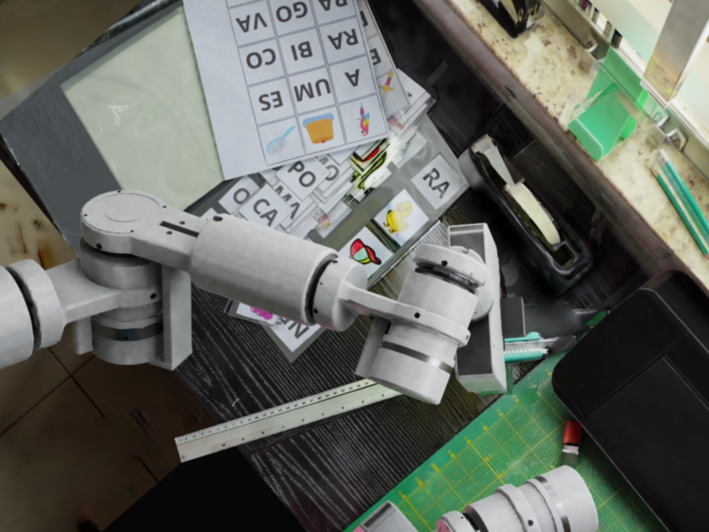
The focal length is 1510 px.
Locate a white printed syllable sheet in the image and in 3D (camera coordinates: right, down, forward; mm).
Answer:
(226, 2), at (-159, -327, 1872)

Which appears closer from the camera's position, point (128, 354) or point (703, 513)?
point (128, 354)

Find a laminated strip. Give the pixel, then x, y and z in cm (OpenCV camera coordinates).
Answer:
(430,178), at (9.2, -10.7, 183.3)

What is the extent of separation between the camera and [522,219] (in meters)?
1.804

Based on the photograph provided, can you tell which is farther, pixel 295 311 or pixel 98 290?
pixel 98 290

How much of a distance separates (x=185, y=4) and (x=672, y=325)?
0.720m

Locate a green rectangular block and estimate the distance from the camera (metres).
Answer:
(608, 133), 1.600 metres

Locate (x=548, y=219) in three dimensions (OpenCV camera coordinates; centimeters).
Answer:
(22.1, -5.3, 171.1)

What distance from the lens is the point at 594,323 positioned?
1.794 m

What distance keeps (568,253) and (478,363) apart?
0.383 metres

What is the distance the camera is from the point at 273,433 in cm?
181.7

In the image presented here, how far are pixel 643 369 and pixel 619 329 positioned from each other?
0.052m

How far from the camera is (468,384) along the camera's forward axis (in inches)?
59.45

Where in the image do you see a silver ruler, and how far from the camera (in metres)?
(190, 452), 1.824 metres

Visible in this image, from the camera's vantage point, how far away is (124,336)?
144.8cm

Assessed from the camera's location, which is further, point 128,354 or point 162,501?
point 162,501

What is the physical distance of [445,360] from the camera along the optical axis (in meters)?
1.282

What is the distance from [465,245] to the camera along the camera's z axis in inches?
58.45

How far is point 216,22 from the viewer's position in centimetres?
186.9

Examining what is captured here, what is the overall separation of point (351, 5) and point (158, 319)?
57.8cm

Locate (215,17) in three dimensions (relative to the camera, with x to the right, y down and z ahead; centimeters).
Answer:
(-17.3, -30.8, 187.0)
